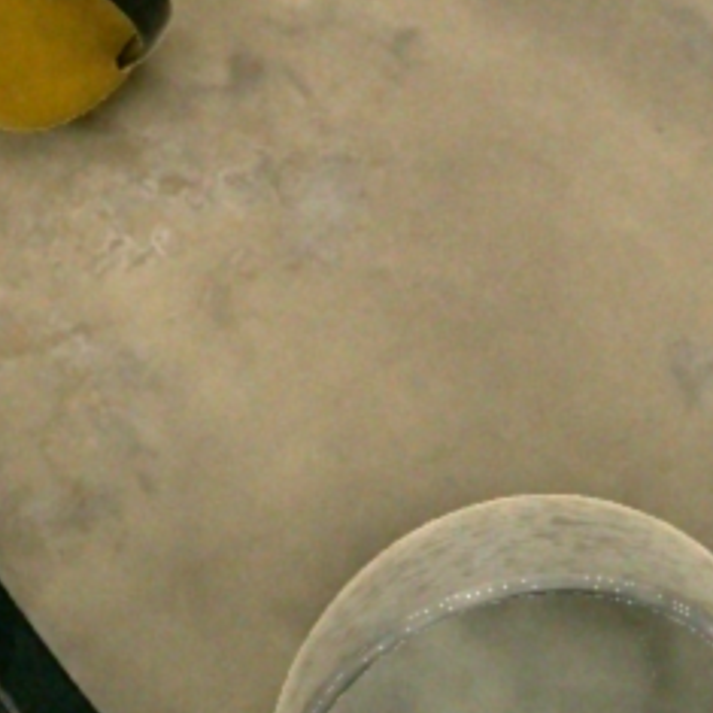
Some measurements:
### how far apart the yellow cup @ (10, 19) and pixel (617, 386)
0.185 m

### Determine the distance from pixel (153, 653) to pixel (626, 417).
0.140 m

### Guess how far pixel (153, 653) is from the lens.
0.194 m

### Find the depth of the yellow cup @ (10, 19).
0.173 m

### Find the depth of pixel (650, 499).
0.177 m

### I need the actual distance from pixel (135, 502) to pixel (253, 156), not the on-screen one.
0.106 m

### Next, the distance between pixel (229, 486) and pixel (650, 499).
0.109 m

